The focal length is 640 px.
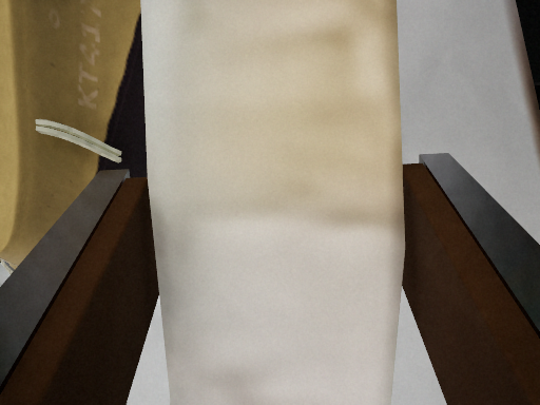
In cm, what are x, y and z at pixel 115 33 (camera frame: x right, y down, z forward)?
(-4.4, -4.9, 18.5)

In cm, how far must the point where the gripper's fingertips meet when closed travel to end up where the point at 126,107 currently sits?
11.4

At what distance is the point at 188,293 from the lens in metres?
0.074

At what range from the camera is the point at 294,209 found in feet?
0.240

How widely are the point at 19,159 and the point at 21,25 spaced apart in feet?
0.102

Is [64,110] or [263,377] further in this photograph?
[64,110]

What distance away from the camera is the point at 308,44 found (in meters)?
0.075

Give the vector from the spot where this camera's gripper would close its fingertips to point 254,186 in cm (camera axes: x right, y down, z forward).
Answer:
(-0.3, -0.4, -1.1)

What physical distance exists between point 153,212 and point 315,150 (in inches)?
0.81

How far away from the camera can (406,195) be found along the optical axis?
0.249ft

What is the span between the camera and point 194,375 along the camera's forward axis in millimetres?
74

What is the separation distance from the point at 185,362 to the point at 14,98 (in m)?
0.096

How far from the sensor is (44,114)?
6.14 inches

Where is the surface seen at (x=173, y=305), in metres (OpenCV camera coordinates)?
(-0.011, 0.012, 0.075)

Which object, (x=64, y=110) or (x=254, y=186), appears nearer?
(x=254, y=186)

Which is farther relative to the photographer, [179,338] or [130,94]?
[130,94]

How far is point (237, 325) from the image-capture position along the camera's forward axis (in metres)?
0.073

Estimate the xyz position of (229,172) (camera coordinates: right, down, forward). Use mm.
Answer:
(-5, -3, 74)

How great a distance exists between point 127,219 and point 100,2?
130 mm

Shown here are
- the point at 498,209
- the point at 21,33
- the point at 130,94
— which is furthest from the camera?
the point at 130,94

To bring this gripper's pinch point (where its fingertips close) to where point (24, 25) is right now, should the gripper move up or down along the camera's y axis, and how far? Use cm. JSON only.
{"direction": "up", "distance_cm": 4.4}

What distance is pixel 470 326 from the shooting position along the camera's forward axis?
0.052 m

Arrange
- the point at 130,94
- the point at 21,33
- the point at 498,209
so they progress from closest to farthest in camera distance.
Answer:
the point at 498,209, the point at 21,33, the point at 130,94

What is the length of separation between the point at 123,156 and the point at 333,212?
123mm

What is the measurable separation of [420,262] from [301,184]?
16 mm

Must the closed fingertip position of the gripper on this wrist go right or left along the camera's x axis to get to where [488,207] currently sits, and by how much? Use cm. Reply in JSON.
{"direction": "right", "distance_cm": 2.1}

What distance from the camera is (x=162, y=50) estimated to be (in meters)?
0.077
